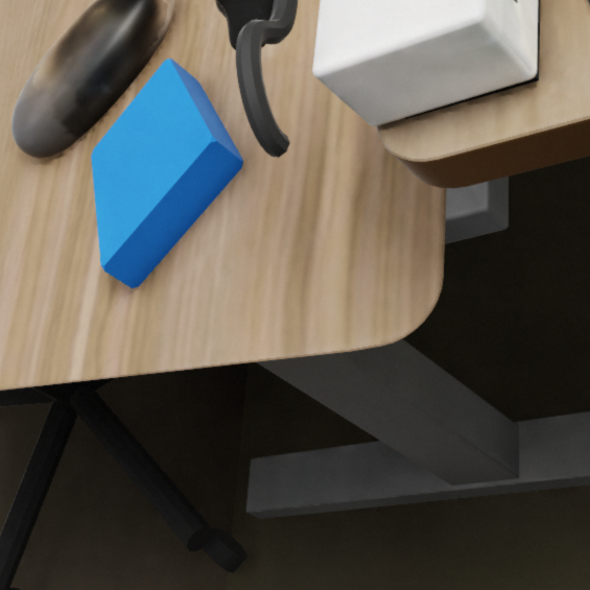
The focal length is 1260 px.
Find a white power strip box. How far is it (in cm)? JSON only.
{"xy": [438, 29], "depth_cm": 44.2}
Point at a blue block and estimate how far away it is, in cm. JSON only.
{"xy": [181, 154], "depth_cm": 71.8}
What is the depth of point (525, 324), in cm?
144.3
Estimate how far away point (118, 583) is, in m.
1.683
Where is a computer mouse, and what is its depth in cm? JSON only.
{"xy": [127, 12], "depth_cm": 81.4}
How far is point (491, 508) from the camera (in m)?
1.373
